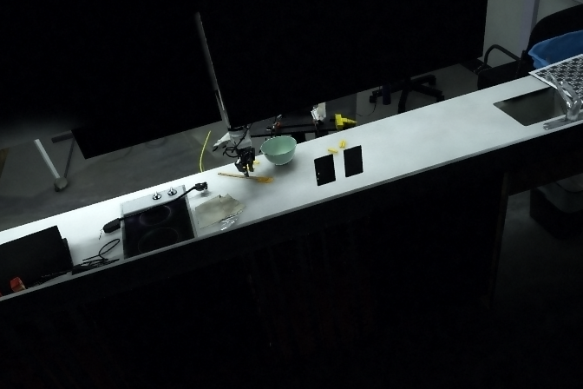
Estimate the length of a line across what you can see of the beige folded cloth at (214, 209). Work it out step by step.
True size ≈ 19.4 cm
Endpoints: (196, 217), (238, 200)
Apparent size = √((238 − 196)² + (217 − 200)²) = 45 px
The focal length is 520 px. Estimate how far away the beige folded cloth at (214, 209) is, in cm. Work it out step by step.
Distance from the camera = focal length × true size ÷ apparent size = 520 × 19.4 ÷ 45 = 224.2 cm
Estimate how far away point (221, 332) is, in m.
2.370
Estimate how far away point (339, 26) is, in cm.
156.5
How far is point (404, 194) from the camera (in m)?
2.037
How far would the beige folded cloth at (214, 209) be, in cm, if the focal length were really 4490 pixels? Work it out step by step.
Distance from the camera = focal length × true size ÷ apparent size = 4490 × 19.4 ÷ 45 = 1935.7 cm
